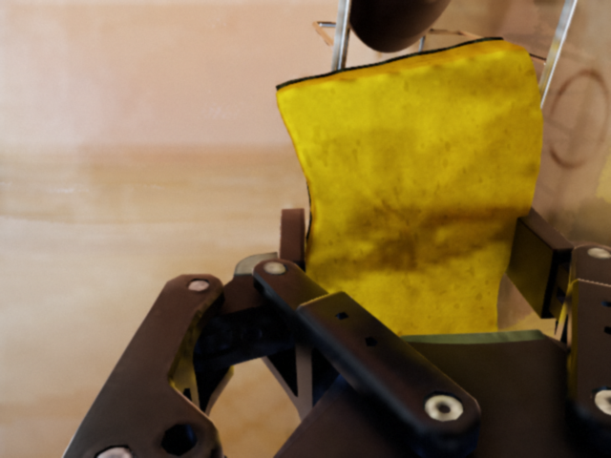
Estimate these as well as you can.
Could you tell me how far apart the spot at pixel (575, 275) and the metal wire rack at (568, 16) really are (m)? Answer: 0.080 meters
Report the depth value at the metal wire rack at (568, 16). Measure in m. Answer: 0.143 meters
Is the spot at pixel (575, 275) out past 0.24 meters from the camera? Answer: No
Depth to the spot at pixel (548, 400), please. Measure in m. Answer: 0.082 meters
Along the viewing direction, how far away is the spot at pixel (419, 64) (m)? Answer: 0.128 meters
